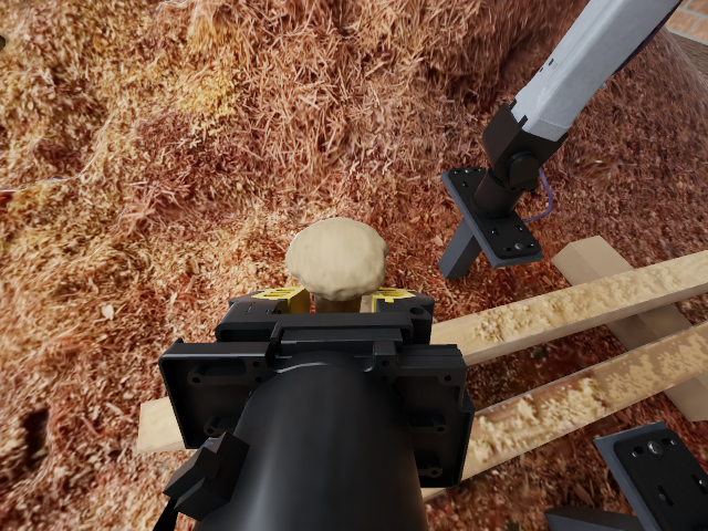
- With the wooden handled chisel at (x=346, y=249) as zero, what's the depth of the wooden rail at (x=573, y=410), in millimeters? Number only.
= 169
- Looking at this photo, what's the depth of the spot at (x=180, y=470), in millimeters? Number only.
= 60
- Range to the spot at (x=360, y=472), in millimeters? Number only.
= 61
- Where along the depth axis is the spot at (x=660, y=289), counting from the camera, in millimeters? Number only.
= 394
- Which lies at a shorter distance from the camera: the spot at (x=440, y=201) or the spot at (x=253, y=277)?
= spot at (x=253, y=277)
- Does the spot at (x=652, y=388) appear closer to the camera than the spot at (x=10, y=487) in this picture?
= Yes.
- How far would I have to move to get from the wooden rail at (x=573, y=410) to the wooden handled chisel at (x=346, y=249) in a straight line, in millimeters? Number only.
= 336
